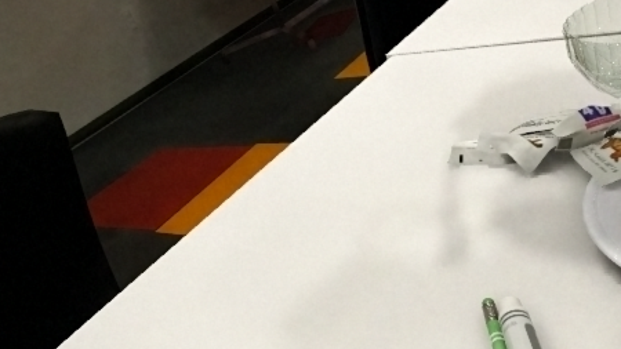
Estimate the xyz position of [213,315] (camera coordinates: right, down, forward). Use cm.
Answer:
(-6.5, 9.4, 43.6)

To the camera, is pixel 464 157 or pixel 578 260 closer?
pixel 578 260

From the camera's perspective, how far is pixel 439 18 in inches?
32.85

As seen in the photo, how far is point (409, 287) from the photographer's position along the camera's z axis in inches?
15.44

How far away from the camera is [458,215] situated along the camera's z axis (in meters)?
0.44

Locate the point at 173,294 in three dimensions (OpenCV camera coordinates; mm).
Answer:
(-99, 87, 476)

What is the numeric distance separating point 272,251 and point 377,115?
0.696ft

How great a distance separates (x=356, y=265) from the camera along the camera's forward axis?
431 millimetres

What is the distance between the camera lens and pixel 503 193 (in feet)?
1.46

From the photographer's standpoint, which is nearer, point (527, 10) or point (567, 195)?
point (567, 195)

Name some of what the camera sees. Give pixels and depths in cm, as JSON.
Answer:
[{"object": "sugar packet", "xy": [465, 156], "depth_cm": 49.7}, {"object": "white seasoning packet", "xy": [613, 155], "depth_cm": 41.2}]

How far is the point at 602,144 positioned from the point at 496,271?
0.415 ft

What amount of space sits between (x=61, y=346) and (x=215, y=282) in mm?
118

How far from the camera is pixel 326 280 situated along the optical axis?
0.43m

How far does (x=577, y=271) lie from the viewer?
0.36 meters

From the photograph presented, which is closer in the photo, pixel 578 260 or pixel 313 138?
pixel 578 260

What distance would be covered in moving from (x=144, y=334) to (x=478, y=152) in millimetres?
271

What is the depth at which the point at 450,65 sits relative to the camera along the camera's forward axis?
684 mm
